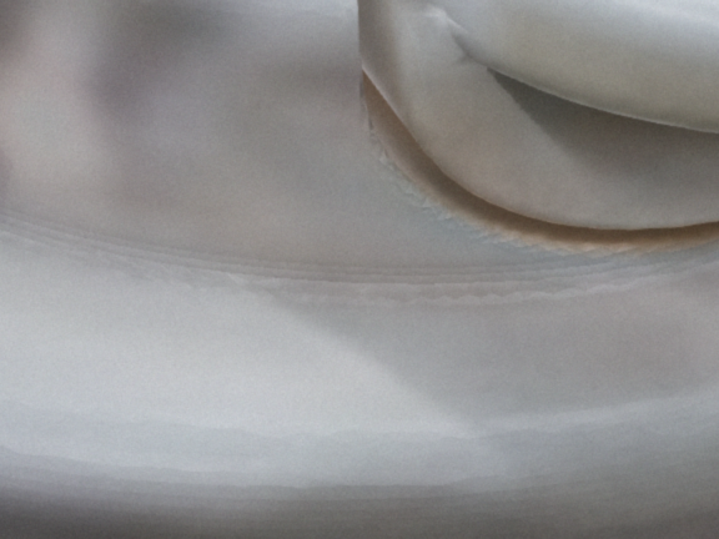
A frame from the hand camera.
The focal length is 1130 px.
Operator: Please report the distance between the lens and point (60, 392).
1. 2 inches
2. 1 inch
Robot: 2. 1 inch
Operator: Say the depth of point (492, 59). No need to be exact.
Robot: 1 inch
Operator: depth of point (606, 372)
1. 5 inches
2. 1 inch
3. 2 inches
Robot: 2. 1 inch
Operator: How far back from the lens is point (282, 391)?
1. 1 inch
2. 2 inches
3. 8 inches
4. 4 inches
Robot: 1. 1 inch
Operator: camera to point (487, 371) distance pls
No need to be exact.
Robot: 1 inch
